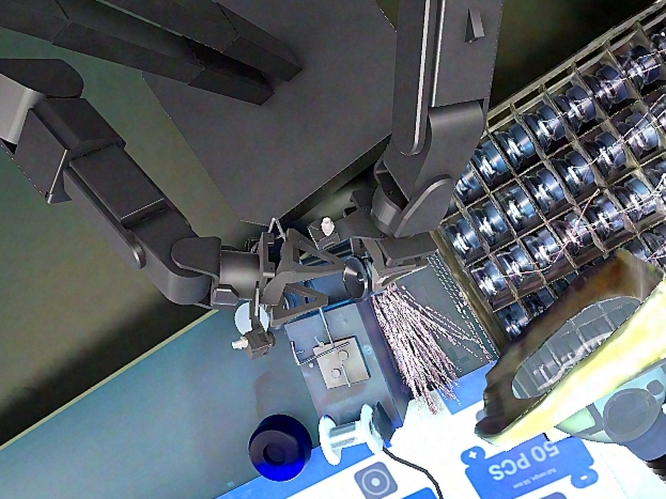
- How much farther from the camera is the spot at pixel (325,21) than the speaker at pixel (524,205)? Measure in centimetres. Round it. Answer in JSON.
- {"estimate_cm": 60}
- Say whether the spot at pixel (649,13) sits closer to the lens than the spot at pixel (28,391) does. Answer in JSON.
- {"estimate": true}
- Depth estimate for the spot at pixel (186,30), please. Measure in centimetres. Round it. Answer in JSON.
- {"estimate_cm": 91}
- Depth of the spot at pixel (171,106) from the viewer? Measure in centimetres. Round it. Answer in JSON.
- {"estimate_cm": 148}
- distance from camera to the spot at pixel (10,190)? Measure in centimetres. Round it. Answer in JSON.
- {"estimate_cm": 199}
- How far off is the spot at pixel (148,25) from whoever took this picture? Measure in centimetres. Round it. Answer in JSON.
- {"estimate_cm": 96}
